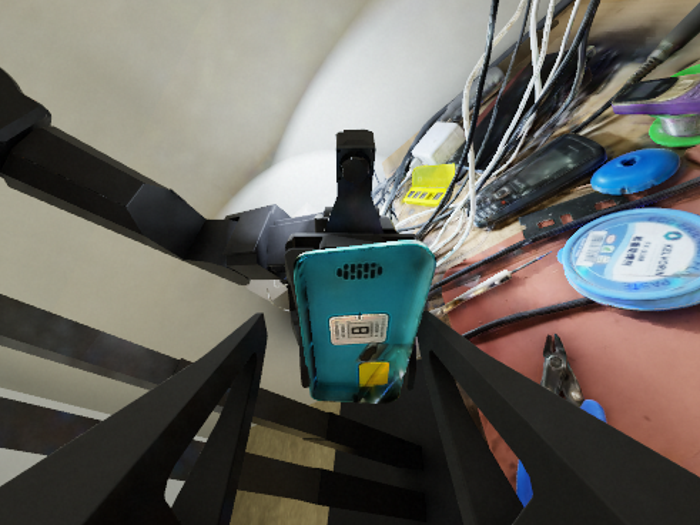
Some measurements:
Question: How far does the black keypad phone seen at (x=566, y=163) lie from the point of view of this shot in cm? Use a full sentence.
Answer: From where the picture was taken, the black keypad phone seen at (x=566, y=163) is about 24.4 cm away.

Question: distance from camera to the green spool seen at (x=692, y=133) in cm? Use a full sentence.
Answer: The range from the camera to the green spool seen at (x=692, y=133) is 19.7 cm.

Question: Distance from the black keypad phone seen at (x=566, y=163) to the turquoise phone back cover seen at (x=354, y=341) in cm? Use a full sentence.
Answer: The turquoise phone back cover seen at (x=354, y=341) and the black keypad phone seen at (x=566, y=163) are 25.9 cm apart.

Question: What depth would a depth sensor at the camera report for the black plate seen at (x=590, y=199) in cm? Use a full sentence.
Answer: The z-distance from the camera to the black plate seen at (x=590, y=199) is 22.4 cm.

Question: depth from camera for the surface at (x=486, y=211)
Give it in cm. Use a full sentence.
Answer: The surface at (x=486, y=211) has a depth from the camera of 27.9 cm.

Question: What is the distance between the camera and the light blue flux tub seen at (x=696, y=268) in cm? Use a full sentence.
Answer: The light blue flux tub seen at (x=696, y=268) lies at roughly 15.7 cm from the camera.

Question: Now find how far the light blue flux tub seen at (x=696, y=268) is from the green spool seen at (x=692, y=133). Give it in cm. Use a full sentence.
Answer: The direct distance between the green spool seen at (x=692, y=133) and the light blue flux tub seen at (x=696, y=268) works out to 12.1 cm.

